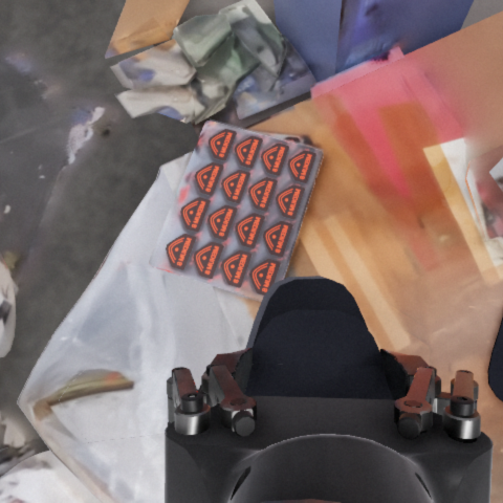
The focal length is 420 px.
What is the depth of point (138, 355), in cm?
69.8
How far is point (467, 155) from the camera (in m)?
0.466
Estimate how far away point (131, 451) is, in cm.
76.0
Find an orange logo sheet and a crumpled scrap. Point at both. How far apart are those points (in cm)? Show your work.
Orange logo sheet: at (218, 217), depth ≈ 44.5 cm
Crumpled scrap: at (194, 40), depth ≈ 55.1 cm
Gap across the image ≈ 24.7 cm
Depth gap = 55.1 − 44.5 = 10.6 cm
Total distance = √(gap across the image² + depth gap²) = √(24.7² + 10.6²) = 26.9 cm
